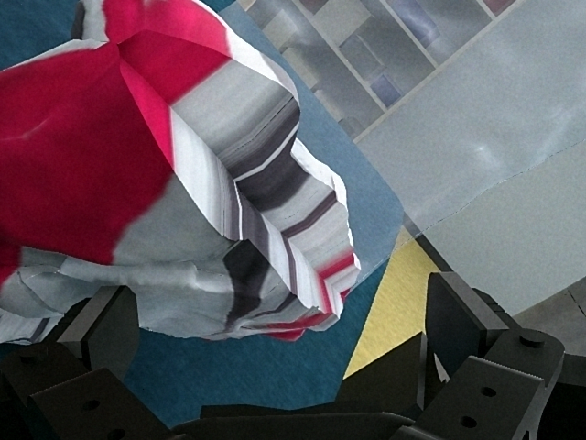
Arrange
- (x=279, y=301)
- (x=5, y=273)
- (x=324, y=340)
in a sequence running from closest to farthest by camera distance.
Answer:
1. (x=5, y=273)
2. (x=279, y=301)
3. (x=324, y=340)

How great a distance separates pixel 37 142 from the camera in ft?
0.34

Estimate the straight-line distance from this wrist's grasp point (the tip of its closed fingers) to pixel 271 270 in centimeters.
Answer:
0.9

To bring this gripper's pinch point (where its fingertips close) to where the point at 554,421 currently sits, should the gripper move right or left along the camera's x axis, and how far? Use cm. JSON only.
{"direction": "right", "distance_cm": 5.6}

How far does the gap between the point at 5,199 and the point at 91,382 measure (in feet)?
0.17

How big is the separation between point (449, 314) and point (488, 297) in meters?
0.01

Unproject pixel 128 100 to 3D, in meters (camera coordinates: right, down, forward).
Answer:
(-0.032, -0.023, 0.097)

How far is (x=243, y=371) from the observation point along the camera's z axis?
0.30 m

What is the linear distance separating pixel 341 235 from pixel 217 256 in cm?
7.8

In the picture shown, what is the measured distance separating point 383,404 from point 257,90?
445 millimetres

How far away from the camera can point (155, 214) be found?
11.0 cm

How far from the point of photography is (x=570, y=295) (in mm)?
454

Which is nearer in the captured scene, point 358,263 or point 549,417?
point 549,417

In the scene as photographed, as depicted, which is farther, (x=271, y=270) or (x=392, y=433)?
(x=271, y=270)

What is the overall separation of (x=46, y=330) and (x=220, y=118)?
0.11 m

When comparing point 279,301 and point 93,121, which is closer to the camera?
point 93,121

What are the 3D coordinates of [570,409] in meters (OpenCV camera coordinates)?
(0.055, 0.037, 0.098)

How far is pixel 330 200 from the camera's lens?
0.17 metres

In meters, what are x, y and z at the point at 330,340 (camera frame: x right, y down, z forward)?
(0.030, 0.098, 0.405)

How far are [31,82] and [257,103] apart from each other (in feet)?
0.17

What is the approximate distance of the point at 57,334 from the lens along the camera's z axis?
0.12 m

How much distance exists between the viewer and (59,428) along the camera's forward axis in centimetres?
7.1

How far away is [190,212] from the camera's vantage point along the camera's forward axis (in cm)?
11.3

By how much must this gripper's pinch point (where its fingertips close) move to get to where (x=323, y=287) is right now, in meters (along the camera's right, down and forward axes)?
(0.016, 0.006, 0.063)

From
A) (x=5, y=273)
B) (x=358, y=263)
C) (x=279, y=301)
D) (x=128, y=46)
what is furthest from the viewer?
(x=358, y=263)

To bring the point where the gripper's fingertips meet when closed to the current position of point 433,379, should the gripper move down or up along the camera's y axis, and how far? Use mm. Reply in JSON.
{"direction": "down", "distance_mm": 134}

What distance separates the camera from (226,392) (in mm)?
280
